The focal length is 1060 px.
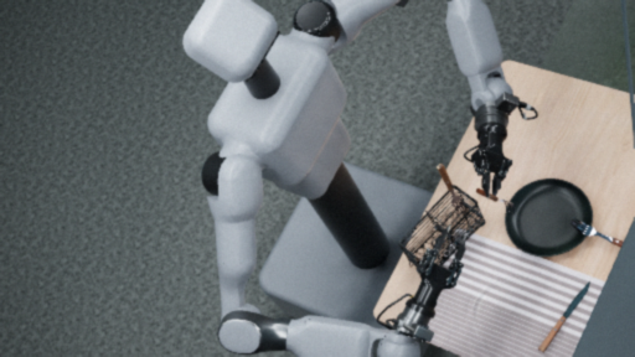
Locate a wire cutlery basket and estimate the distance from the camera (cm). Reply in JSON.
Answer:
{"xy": [469, 208], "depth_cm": 265.6}

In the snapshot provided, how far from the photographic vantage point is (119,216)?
375.3 centimetres

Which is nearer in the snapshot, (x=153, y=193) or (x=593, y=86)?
(x=593, y=86)

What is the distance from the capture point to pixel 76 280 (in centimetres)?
368.1

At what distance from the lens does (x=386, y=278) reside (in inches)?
120.18

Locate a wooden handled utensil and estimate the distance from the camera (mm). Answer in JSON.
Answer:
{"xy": [448, 184], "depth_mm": 2563}

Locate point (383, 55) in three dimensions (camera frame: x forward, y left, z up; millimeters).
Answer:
(3732, -234, 435)

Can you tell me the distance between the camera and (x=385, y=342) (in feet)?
7.59

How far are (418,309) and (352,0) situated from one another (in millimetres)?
711

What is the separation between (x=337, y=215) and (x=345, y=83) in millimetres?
1048

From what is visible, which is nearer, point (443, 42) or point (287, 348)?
point (287, 348)

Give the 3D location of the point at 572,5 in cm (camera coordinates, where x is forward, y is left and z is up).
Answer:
(359.3, -86.5, 58.7)

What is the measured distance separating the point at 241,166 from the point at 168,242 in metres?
1.44

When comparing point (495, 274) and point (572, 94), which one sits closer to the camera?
point (495, 274)

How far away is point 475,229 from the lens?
2622 millimetres

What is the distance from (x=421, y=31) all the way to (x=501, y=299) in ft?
4.70

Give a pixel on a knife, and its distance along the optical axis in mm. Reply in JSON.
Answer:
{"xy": [542, 347], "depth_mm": 2459}

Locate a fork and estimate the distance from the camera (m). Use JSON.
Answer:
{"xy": [619, 243], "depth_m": 2.503}

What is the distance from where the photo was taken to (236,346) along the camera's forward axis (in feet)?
7.68

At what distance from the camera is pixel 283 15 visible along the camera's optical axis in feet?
12.97

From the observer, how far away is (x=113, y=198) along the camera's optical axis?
3.80m
